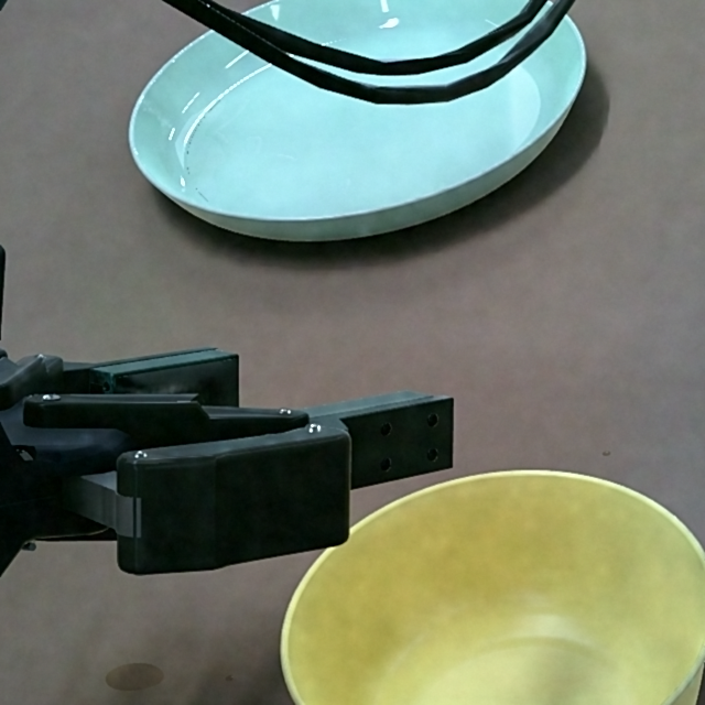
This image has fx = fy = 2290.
Taking depth into account, the spot at pixel (425, 548) and the spot at pixel (505, 552) are 24 mm apart.
In terms of distance to the camera, between the spot at pixel (505, 552) and the spot at pixel (190, 316) the larger belongs to the spot at pixel (190, 316).
In this image, the depth of the spot at pixel (438, 183) is roughly 880 mm.
The camera is separated from the spot at pixel (39, 410) by 550 mm.
